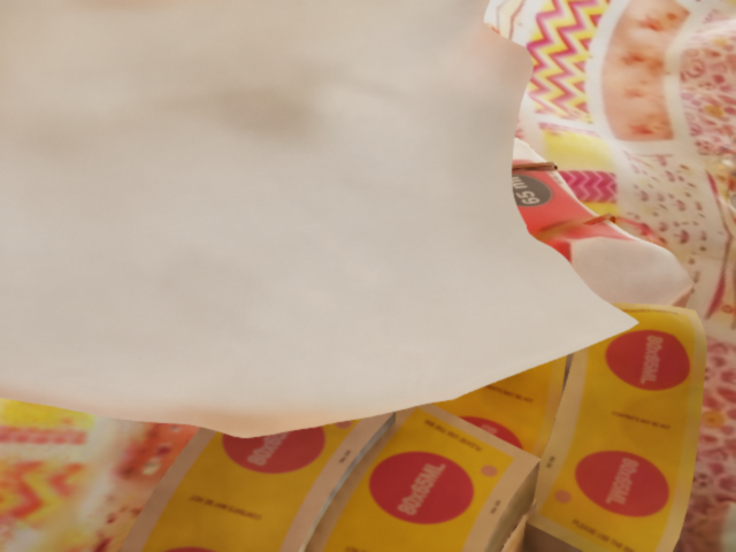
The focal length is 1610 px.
Q: Looking at this photo, what's the depth of the spot at (239, 78) in mm?
A: I'd say 659 millimeters.
Q: What's the z-distance of the spot at (179, 247) from the camera in mm?
A: It's roughly 571 millimeters from the lens.
Q: Range to the spot at (197, 129) in mm?
A: About 631 millimeters from the camera.
Q: Compute the norm of the vector from the spot at (465, 36) to the spot at (197, 129). (in mm)
A: Just about 117 millimeters.
Q: how far away is the spot at (558, 182) from the camera in this shot
(in mm)
A: I'd say 878 millimeters.
Q: Is the spot at (603, 104) nearer to the camera than the spot at (286, 245), or the other way round?
A: That's the spot at (286, 245).
Q: Could you estimate how far the spot at (465, 36) is from the camera in mm?
A: Its depth is about 657 millimeters.
